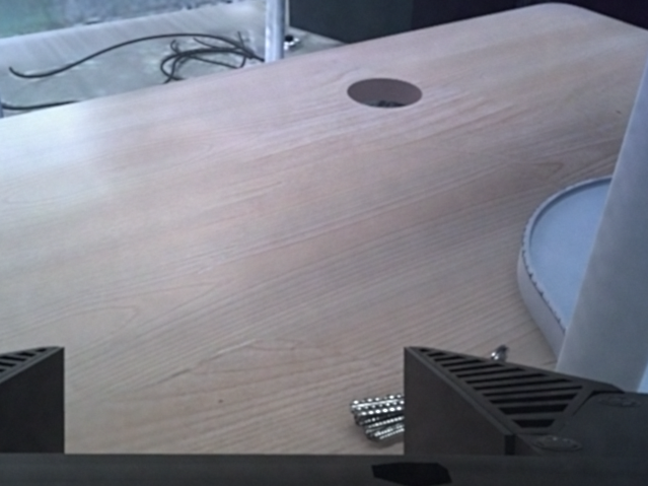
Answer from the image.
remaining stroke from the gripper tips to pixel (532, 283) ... 142 millimeters
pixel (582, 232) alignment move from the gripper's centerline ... 149 millimeters to the right; 39 millimeters up
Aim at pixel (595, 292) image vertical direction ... up
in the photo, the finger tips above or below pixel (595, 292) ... below
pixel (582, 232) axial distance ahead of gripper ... 174 millimeters
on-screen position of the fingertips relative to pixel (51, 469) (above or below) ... above
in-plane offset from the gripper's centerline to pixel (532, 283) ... 115 millimeters to the right; 18 millimeters up
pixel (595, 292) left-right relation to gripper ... right
